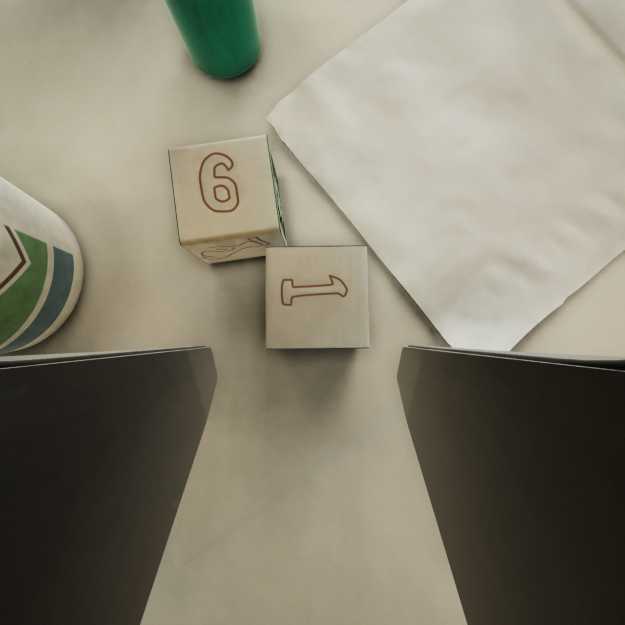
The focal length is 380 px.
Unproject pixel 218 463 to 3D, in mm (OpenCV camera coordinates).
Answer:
(-34, 54, 137)

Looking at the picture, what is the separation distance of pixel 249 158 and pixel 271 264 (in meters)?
0.033

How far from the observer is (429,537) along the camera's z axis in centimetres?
13.4

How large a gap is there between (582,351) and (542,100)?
94 mm

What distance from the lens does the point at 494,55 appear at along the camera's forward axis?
143 mm

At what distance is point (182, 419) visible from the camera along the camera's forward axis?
76mm

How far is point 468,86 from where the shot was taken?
143mm

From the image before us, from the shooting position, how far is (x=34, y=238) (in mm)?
113

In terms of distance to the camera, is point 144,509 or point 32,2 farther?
point 32,2

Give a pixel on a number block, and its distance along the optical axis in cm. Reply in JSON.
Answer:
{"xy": [319, 296], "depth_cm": 11.0}

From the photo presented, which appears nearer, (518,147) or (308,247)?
(308,247)

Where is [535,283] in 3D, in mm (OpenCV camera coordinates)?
(81, -11, 138)

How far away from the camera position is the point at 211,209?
11.2 centimetres

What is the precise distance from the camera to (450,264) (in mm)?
139

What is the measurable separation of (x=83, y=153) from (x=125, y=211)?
0.028 meters

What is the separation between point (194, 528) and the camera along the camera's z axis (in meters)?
0.136

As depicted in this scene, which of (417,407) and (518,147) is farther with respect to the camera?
(518,147)

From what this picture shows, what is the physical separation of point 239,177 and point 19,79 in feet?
0.363
